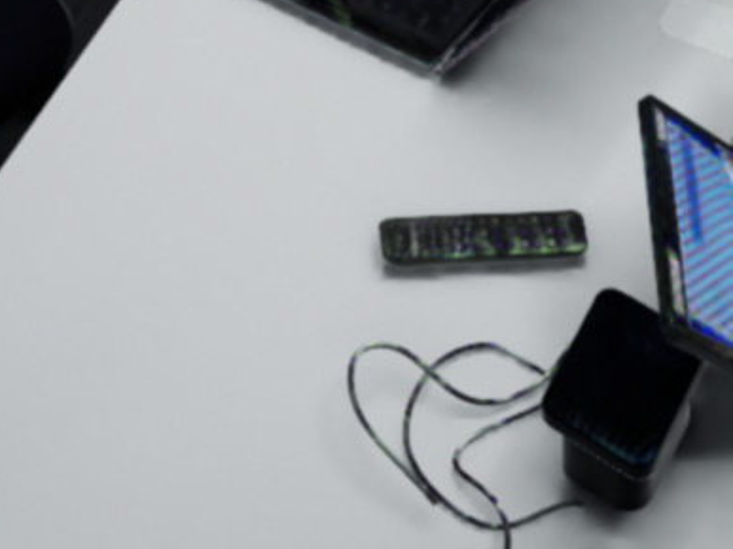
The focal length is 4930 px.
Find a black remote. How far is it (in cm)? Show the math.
Pixel: (527, 228)
Edge pixels: (380, 244), (585, 233)
Apparent size = √((585 − 380)² + (244 − 233)²) = 205 px
True size ≈ 17.6 cm
Depth = focal length × true size / apparent size = 4930 × 17.6 / 205 = 423.3 cm
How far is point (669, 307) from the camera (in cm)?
397.6
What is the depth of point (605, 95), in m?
4.376
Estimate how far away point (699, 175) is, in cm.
412.9
